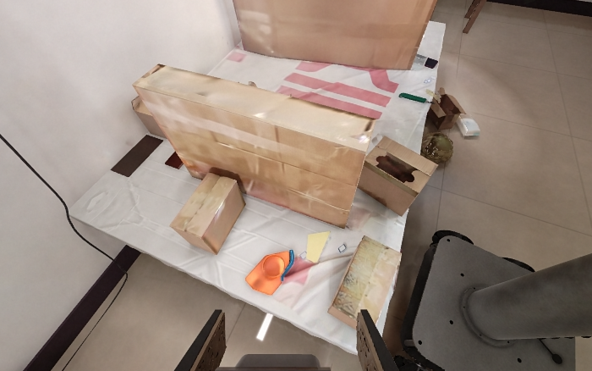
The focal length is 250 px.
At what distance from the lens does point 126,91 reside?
1021 mm

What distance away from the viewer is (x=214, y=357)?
0.450ft

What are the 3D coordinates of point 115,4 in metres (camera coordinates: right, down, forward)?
(-0.625, -0.627, 0.879)

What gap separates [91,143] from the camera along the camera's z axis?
96.7cm

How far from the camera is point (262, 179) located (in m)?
0.825

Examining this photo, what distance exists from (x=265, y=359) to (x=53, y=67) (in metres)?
1.103

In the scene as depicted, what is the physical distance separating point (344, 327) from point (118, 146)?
1099mm

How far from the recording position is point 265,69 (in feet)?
4.615

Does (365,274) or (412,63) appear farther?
(412,63)

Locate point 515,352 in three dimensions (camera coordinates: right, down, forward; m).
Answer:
(0.740, 0.561, 0.843)

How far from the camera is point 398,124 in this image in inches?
45.32

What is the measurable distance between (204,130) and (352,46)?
3.234 feet

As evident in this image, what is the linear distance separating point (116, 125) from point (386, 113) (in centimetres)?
117.2

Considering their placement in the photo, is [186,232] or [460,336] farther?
[460,336]

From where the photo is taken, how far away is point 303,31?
129.8 cm

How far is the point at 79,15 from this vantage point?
2.620 feet

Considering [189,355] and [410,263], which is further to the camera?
[410,263]

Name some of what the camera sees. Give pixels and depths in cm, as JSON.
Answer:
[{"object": "brown carton", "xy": [364, 286], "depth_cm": 64.4}, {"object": "yellow sheet", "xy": [313, 251], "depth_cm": 84.9}]
